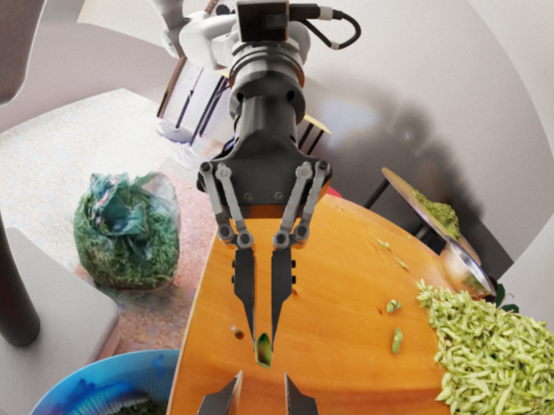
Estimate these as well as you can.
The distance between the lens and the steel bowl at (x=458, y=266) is 52.5 centimetres.
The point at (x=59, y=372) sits 31.0 centimetres from the camera.
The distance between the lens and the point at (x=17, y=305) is 25.2 centimetres.
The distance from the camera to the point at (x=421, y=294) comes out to 37.6 centimetres.
